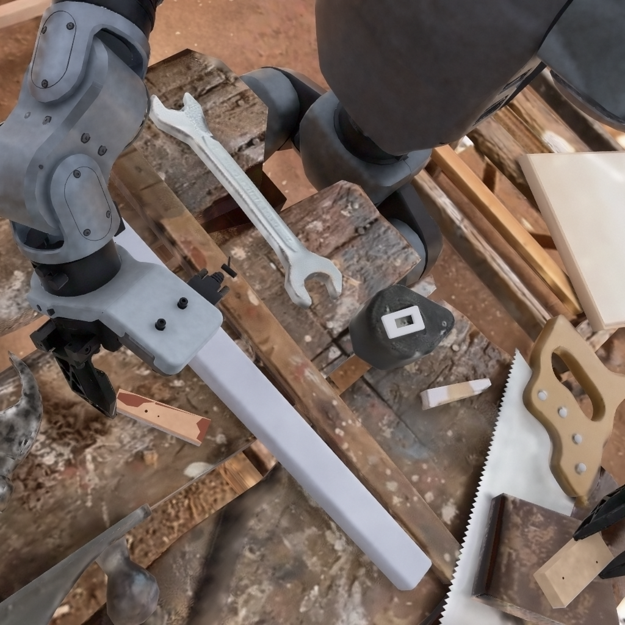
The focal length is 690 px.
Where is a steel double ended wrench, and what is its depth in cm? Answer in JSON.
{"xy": [243, 194], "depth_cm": 62.7}
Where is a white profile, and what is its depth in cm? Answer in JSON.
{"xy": [360, 523], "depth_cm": 52.9}
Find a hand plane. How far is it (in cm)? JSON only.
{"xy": [22, 606], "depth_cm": 40.7}
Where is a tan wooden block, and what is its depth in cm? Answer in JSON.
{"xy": [574, 560], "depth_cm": 53.6}
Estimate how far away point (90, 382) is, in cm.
44.7
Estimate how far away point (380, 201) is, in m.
0.790
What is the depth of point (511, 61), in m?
0.463
